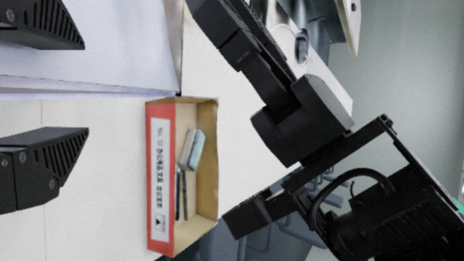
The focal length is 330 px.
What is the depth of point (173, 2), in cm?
35.3
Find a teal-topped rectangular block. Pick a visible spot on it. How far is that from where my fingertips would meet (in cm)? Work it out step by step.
Where the fingertips would meet: pixel (66, 89), depth ≈ 19.9 cm
Teal-topped rectangular block: pixel (191, 158), depth ≈ 79.4 cm
Forward = object depth − fingertip depth = 79.4 − 19.9 = 59.5 cm
Right of the fingertips ≈ 6.5 cm
Down from the fingertips ≈ 5.1 cm
Total distance = √(forward² + right² + down²) = √(59.5² + 6.5² + 5.1²) = 60.1 cm
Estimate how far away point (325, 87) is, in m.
0.291
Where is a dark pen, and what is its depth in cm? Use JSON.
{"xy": [183, 187], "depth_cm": 82.7}
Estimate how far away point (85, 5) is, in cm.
23.4
